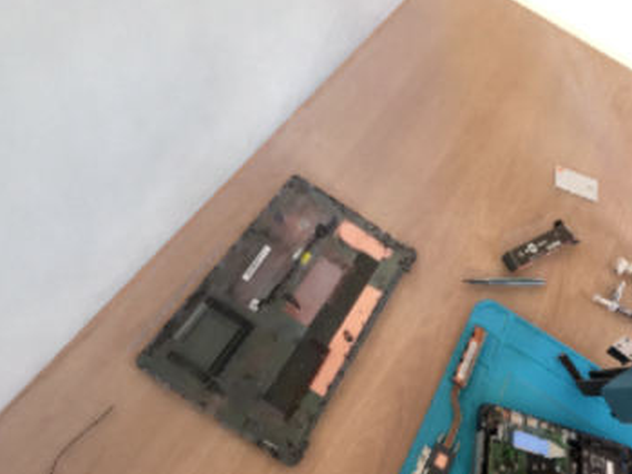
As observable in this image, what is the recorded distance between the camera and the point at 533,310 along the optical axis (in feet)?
1.742

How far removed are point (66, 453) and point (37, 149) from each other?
0.321 metres

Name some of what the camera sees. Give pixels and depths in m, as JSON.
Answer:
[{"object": "grey laptop bottom cover", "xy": [281, 362], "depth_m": 0.420}, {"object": "laptop heatsink", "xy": [442, 453], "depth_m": 0.392}]

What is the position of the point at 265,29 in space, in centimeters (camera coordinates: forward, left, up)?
(44.4, 6.0, 22.5)

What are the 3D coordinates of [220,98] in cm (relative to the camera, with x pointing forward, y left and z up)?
(43.0, 11.3, 14.8)

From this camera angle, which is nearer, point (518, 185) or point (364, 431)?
point (364, 431)

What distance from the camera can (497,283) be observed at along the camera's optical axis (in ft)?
1.751

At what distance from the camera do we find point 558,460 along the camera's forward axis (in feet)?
1.322

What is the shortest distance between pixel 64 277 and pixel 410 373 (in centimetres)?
43.0

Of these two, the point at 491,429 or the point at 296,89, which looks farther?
the point at 296,89

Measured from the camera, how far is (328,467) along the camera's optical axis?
36.8 cm

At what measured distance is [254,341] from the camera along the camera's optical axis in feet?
1.408

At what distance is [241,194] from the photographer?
542 mm

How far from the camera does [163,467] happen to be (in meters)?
0.341

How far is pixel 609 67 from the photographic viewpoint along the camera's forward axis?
88.7 centimetres

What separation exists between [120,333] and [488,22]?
0.987 meters

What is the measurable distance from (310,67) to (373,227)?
0.278 meters
